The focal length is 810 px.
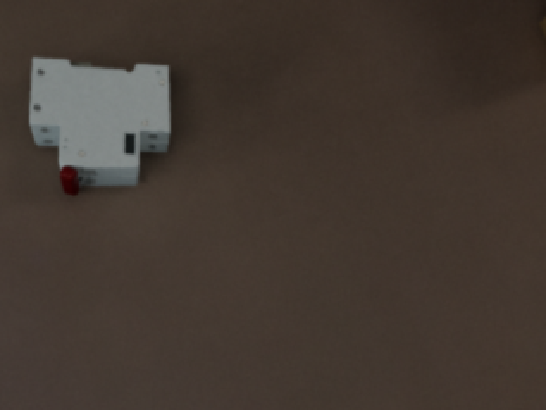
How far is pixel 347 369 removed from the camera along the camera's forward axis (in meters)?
0.491

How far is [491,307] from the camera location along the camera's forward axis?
51.8 centimetres

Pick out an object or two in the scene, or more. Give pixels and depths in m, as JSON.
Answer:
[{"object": "white circuit breaker", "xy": [88, 140], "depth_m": 0.463}]

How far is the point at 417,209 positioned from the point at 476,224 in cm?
4.2

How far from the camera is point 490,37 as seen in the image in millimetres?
572

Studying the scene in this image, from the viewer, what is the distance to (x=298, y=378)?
485mm

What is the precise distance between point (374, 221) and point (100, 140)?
0.178m

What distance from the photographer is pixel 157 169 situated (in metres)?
0.504

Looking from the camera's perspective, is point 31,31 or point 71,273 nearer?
point 71,273

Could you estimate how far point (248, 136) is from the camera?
0.520m

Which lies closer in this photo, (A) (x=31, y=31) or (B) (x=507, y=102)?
(A) (x=31, y=31)

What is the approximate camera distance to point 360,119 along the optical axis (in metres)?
0.537

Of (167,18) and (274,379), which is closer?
(274,379)

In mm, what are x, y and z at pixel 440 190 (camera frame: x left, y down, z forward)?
(-112, -10, 534)

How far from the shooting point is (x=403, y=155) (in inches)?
21.09

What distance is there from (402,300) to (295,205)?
0.091 metres

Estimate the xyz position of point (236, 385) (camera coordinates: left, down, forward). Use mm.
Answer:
(21, 106, 478)

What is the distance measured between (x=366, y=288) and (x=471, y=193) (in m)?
0.101
